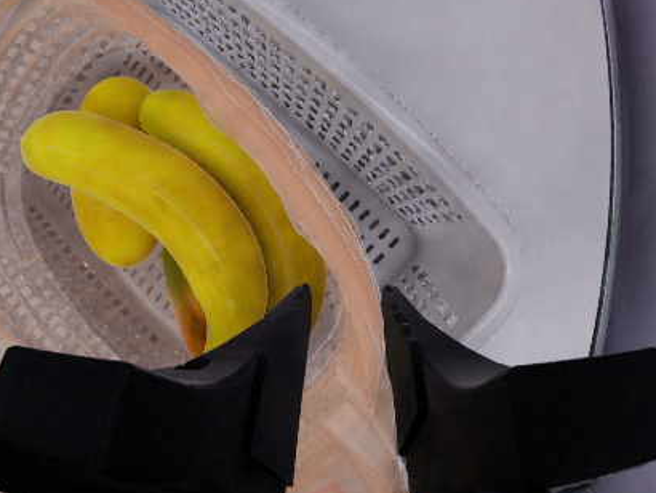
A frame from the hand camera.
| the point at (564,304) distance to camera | 29.0 centimeters. |
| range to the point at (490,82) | 25.9 centimeters. |
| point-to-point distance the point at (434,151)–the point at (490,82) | 13.8 centimeters. |
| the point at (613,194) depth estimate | 28.2 centimeters. |
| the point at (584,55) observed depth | 24.6 centimeters. |
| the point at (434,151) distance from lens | 17.0 centimeters. |
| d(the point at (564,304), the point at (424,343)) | 26.7 centimeters. |
